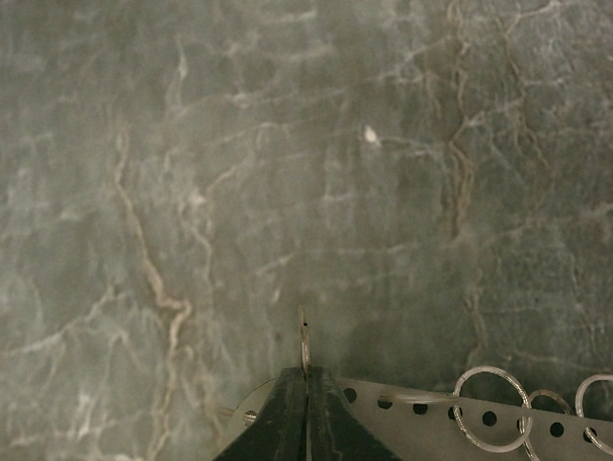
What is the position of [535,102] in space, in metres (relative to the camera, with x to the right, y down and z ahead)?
(0.074, -0.041, 0.183)

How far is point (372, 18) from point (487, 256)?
0.086m

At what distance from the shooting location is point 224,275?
0.177 meters

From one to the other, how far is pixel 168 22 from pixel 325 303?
0.105 m

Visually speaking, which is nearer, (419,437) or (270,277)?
(419,437)

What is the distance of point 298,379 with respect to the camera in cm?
13.1

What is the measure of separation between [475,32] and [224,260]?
110 millimetres

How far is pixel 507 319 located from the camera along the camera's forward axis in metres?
0.174

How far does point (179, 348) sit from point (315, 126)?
0.267 feet

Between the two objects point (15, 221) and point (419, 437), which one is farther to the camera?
point (15, 221)

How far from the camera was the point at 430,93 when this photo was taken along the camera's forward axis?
184 millimetres

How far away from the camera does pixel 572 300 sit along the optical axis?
17.5 cm

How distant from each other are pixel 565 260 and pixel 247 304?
0.100 meters

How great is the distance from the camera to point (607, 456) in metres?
0.160

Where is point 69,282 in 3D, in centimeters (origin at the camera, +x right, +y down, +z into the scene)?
(-7.4, 1.6, 17.8)

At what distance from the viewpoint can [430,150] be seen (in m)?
0.181

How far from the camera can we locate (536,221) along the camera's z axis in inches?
7.00

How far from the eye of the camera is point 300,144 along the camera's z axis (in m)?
0.182

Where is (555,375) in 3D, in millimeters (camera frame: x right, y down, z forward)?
(75, 44, 172)

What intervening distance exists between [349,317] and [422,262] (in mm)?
28
